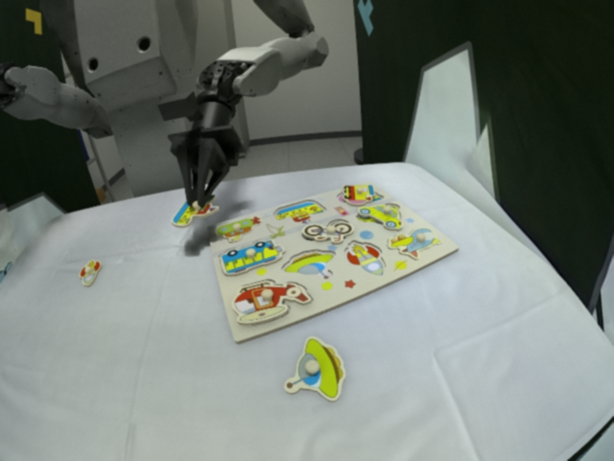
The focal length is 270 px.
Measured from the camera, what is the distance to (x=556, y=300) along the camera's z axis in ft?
0.756

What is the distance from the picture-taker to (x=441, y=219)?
38.7 cm

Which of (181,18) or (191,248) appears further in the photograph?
(181,18)

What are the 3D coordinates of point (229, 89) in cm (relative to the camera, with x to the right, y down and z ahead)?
(-12.5, -22.7, 38.8)

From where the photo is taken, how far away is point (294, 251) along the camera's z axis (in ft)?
1.130

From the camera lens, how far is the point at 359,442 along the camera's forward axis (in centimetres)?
16.1

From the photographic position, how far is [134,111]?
1.537 ft

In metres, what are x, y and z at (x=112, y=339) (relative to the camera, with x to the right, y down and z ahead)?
(-0.225, 0.126, 0.242)

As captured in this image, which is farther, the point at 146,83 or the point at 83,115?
the point at 83,115

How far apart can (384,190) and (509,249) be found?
23.9 centimetres

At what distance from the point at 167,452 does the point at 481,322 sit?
32.0cm

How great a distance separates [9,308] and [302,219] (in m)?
0.569

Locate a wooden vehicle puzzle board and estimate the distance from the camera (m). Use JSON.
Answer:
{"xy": [341, 264], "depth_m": 0.318}

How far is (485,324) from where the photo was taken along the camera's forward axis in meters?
0.231

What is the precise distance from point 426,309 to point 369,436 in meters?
0.143

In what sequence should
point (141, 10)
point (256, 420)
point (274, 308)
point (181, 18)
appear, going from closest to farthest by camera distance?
point (256, 420) < point (274, 308) < point (141, 10) < point (181, 18)

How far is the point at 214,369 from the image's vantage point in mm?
221

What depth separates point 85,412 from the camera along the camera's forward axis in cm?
16.4
